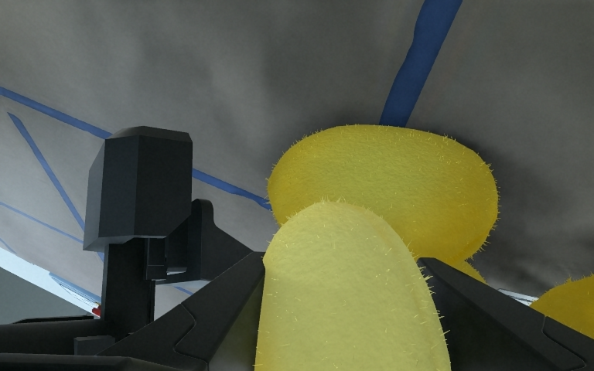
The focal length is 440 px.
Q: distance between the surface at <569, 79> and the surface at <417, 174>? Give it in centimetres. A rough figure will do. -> Straight line: 5 centimetres.
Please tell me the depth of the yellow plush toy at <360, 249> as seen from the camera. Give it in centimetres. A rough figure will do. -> It's roughly 8 centimetres from the lens.
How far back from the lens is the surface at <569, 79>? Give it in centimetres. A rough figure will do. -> Roughly 13 centimetres from the viewpoint.
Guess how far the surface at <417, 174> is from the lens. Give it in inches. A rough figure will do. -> Maybe 6 inches.
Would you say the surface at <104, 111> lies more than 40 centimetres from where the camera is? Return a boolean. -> false
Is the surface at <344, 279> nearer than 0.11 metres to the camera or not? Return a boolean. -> true
